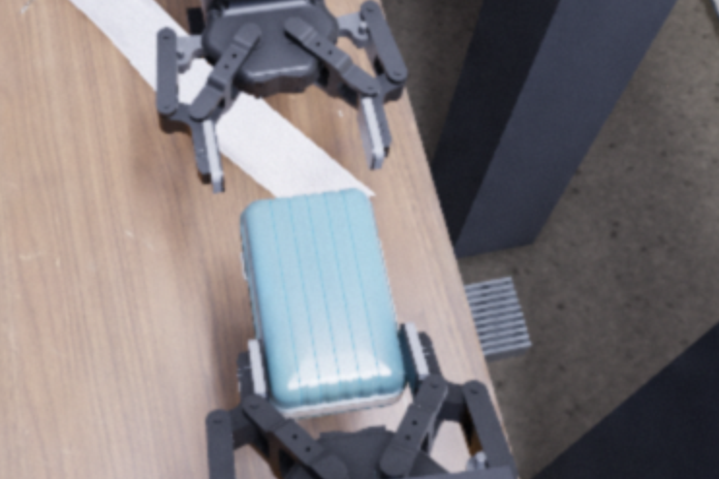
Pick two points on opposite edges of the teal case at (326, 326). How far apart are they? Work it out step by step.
Real size ≈ 11.8 cm
Edges: (300, 194), (343, 412)
Size in the image = √((343 − 300)² + (412 − 194)²) = 222 px
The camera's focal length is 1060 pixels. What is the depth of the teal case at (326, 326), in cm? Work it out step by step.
Distance = focal length × real size ÷ size in the image = 1060 × 11.8 ÷ 222 = 56.3 cm
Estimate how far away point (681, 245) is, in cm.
170.4
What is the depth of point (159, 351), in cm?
71.8
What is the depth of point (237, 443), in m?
0.505
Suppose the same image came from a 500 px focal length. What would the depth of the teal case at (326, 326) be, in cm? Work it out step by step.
Distance = focal length × real size ÷ size in the image = 500 × 11.8 ÷ 222 = 26.6 cm
